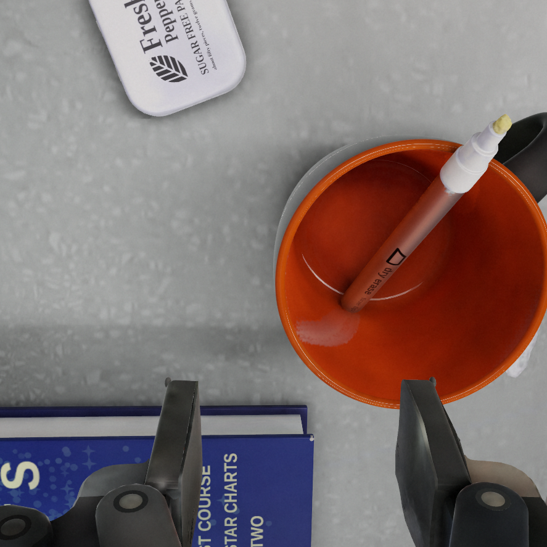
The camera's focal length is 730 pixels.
What distance separates the dry erase marker at 452,190 from the camera, in centimeters? -> Depth: 21.8 cm.
please estimate depth for the small white tin at 188,33
Give it in centimeters. -> 27.5 cm from the camera.
Relative to the camera, is the spot at 384,489 nearer than the spot at 451,203? Return a boolean. -> False
Find the depth of the spot at 459,327. Give it in centimeters. -> I'd say 27.2 cm.
Find the depth of the spot at 344,386. Give it in centimeters. -> Depth: 23.8 cm.
